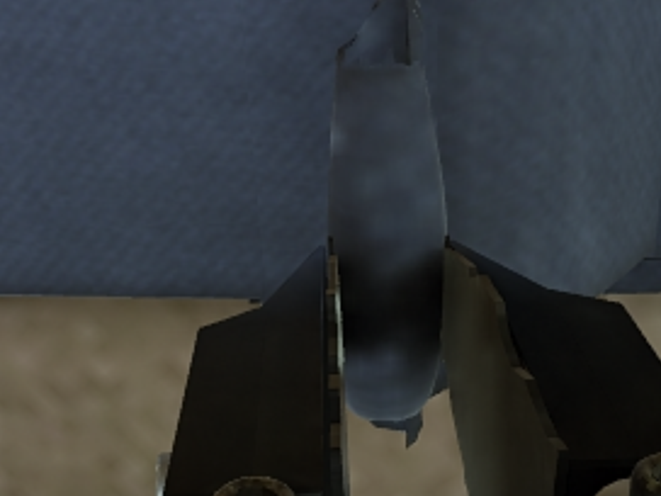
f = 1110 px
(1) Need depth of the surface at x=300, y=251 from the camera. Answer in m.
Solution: 0.23m
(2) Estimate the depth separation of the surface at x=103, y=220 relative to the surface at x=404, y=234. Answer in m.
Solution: 0.11m
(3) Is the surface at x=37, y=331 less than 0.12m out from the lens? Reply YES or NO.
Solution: NO
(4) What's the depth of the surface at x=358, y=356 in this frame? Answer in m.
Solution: 0.12m
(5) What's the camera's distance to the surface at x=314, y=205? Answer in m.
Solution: 0.22m
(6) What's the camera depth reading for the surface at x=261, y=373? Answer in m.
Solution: 0.09m
